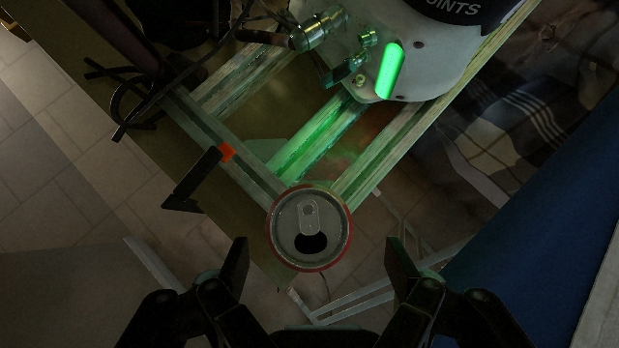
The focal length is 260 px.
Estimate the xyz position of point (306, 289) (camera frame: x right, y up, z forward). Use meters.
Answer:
(-0.014, -0.471, 1.072)

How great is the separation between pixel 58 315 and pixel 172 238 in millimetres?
503

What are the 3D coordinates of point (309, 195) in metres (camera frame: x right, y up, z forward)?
(0.000, -0.015, 0.182)

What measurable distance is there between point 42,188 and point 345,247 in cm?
151.8

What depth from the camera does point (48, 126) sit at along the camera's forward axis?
118.9cm

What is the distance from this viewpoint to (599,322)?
22.1 centimetres

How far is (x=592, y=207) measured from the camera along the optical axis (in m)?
0.246

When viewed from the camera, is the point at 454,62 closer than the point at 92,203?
Yes

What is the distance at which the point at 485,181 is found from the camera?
0.820 meters

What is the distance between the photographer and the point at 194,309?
0.112 meters

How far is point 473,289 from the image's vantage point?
115mm

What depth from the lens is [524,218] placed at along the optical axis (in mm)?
250

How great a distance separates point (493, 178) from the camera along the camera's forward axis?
783 mm

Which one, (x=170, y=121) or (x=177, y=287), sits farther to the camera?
(x=177, y=287)

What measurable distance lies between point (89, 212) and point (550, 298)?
145.4 centimetres

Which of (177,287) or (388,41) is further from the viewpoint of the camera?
(177,287)

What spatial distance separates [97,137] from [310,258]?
1.404 metres
